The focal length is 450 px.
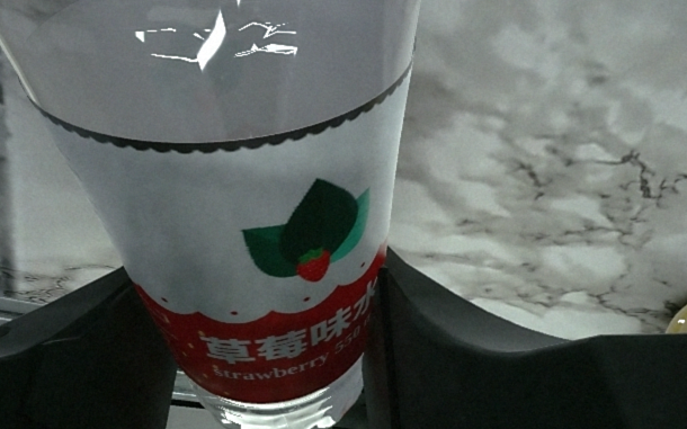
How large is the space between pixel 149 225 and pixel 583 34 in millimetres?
113

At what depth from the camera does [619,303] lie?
0.21 metres

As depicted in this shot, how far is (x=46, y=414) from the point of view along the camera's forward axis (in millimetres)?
66

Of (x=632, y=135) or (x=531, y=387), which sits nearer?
(x=531, y=387)

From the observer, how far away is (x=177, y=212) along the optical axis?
62 mm

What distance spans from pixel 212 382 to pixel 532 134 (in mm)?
114

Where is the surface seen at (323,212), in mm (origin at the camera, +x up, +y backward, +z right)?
(0, -69, -3)

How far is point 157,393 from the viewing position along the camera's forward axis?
11.1cm

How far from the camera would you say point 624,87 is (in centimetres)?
12.7

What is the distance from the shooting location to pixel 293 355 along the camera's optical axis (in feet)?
0.32

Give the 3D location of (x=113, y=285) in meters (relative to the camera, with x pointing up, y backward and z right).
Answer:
(-0.015, -0.094, -0.049)

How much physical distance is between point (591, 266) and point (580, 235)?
0.02 meters

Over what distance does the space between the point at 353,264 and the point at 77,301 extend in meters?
0.06

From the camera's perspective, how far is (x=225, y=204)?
61 mm

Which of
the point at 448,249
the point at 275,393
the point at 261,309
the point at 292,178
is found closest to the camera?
the point at 292,178

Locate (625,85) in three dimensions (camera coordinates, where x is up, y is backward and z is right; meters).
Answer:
(0.036, -0.126, 0.078)

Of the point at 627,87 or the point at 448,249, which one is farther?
the point at 448,249

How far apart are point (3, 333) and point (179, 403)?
0.26 m

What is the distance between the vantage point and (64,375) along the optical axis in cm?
7.1

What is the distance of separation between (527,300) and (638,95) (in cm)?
10.7

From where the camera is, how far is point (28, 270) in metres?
0.17

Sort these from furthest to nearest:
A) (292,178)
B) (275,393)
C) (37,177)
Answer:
1. (37,177)
2. (275,393)
3. (292,178)

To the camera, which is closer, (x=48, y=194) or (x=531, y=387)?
(x=531, y=387)
